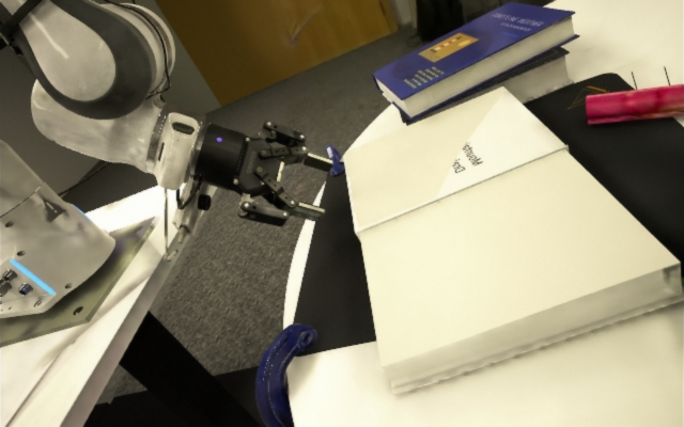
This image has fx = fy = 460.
how far away is the pink tube at (654, 97) from the camera in this shot
Answer in a sentence. By my estimate, the pink tube at (654, 97) is 495mm from the camera.
depth of the white book at (511, 224)
Answer in a sentence. The camera sees the white book at (511, 224) at a depth of 419mm.
From where the camera stands, is the blue book at (462, 64) or the blue clamp at (276, 406) closer? Answer in a sentence. The nearer to the camera, of the blue book at (462, 64) and the blue clamp at (276, 406), is the blue clamp.
what depth is the spot at pixel (508, 10) at
Answer in a sentence. The scene depth at the spot at pixel (508, 10) is 739mm.
Which one is more in the foreground, the spot at pixel (248, 154) or the spot at pixel (460, 385)? Answer in a sentence. The spot at pixel (248, 154) and the spot at pixel (460, 385) differ in depth, and the closer of them is the spot at pixel (460, 385).
From where this photo was taken, how far away is the spot at pixel (607, 398)? Answer in a sentence. In camera coordinates, the spot at pixel (607, 398) has a depth of 310mm.
is the spot at pixel (590, 423) behind the spot at pixel (478, 65) depth-wise
Answer yes or no. no
distance camera the spot at pixel (671, 228)
Answer in a sentence. The depth of the spot at pixel (671, 228) is 389mm.
